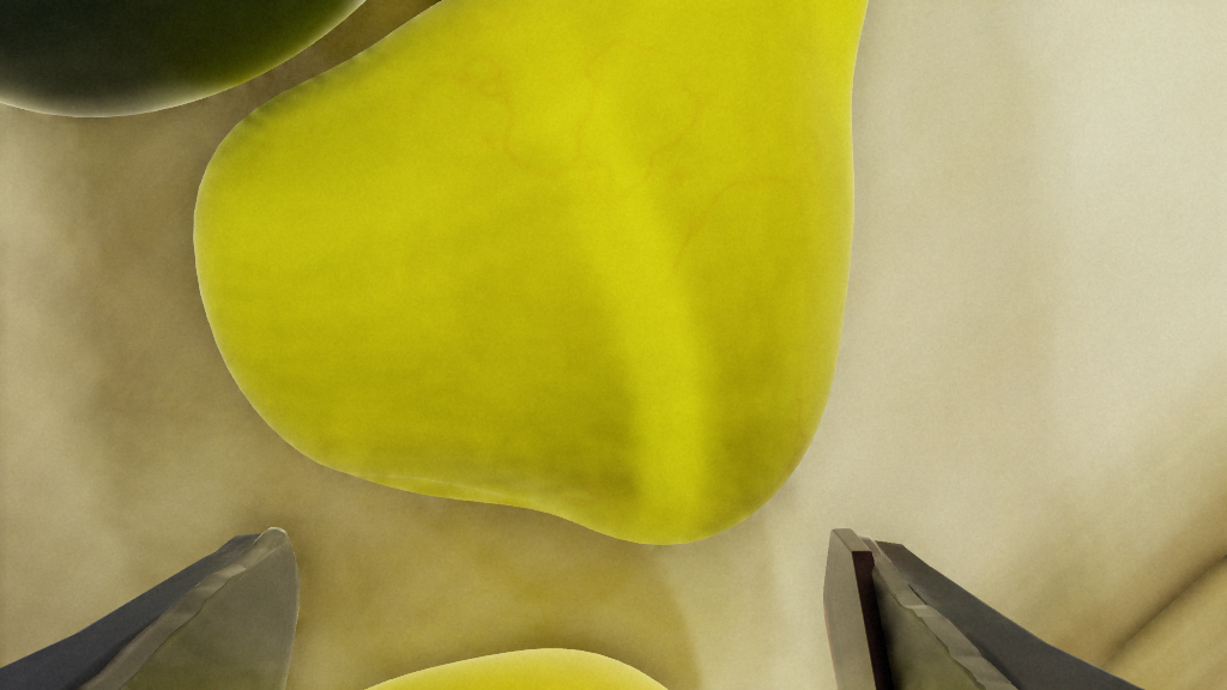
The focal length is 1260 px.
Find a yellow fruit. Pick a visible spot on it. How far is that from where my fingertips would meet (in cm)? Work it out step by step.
Where the fingertips would meet: pixel (557, 517), depth ≈ 14.4 cm
Yellow fruit: pixel (599, 242), depth ≈ 10.6 cm
Ahead = object depth − fingertip depth = 10.6 − 14.4 = -3.8 cm
Right of the fingertips ≈ 0.5 cm
Down from the fingertips ≈ -2.8 cm
Total distance = √(ahead² + right² + down²) = √((-3.8)² + 0.5² + (-2.8)²) = 4.7 cm
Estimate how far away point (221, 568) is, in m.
0.130
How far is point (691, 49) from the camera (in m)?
0.113
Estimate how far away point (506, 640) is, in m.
0.181
